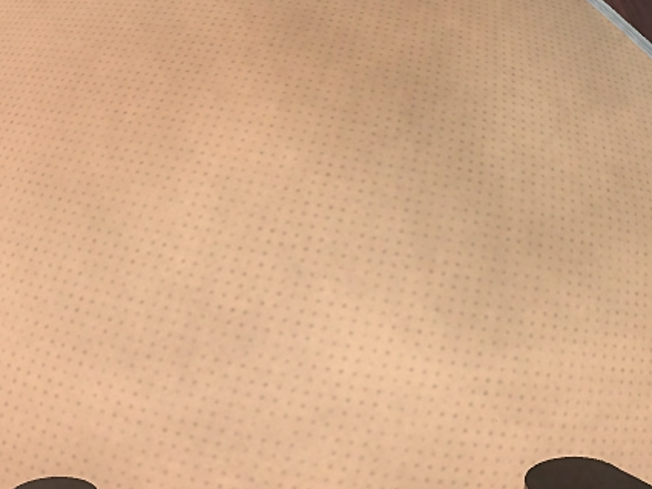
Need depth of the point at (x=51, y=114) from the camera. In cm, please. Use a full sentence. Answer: The depth of the point at (x=51, y=114) is 25.3cm.
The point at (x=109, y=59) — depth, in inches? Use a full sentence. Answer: The estimated depth of the point at (x=109, y=59) from the camera is 10.6in.
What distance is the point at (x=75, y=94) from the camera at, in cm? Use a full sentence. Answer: The point at (x=75, y=94) is at a depth of 25.8cm.
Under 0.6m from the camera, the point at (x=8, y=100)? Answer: Yes.
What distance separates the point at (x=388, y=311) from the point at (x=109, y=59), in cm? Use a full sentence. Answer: From the point at (x=388, y=311) to the point at (x=109, y=59) it is 20.3cm.
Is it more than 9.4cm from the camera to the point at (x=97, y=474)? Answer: Yes.
